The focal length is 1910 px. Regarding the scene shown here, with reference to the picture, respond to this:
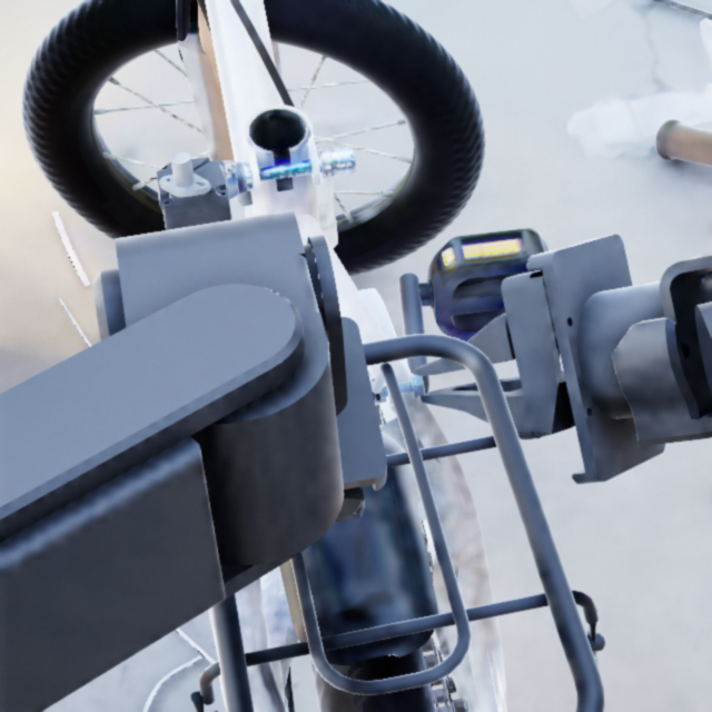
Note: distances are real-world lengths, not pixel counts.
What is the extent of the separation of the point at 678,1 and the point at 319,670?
50.02 inches

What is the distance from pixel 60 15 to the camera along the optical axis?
1.920m

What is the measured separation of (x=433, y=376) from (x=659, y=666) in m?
0.325

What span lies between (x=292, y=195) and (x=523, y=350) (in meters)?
0.153

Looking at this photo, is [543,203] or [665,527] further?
[543,203]

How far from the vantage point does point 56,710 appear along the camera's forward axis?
119.4 cm

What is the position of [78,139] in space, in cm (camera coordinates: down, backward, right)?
(-15.7, -138.8, -20.1)

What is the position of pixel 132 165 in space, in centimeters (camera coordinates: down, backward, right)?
(-16.8, -168.7, -19.7)

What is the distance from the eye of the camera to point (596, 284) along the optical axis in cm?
84.4

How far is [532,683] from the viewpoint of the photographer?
118.0 centimetres

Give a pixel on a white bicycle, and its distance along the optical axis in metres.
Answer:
(270, 125), 0.918 metres

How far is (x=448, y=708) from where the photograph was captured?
0.987 metres

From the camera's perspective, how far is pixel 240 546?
56.1 cm

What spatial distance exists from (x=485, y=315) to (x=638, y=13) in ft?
2.475

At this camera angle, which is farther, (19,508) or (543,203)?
(543,203)

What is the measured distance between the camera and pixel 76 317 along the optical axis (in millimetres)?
1516

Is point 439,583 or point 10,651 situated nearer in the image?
point 10,651

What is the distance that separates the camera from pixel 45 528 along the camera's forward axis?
500mm
